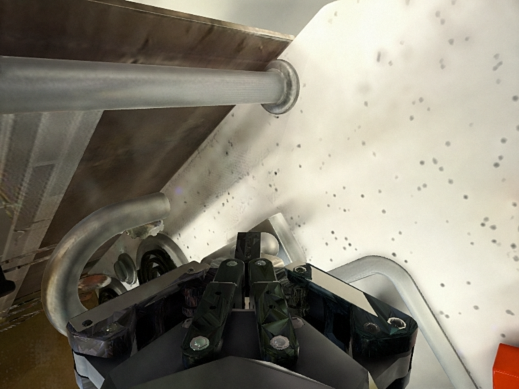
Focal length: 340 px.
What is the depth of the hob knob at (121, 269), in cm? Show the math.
Physical size ≈ 3.6 cm
Opposite edges: (117, 260), (127, 280)
Size in the image = √((127 − 117)² + (280 − 260)²) = 22 px
Distance from the camera = focal length × physical size / size in the image = 340 × 3.6 / 22 = 55.6 cm
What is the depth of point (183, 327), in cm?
12.6
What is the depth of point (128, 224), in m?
0.207
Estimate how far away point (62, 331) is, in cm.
20.0
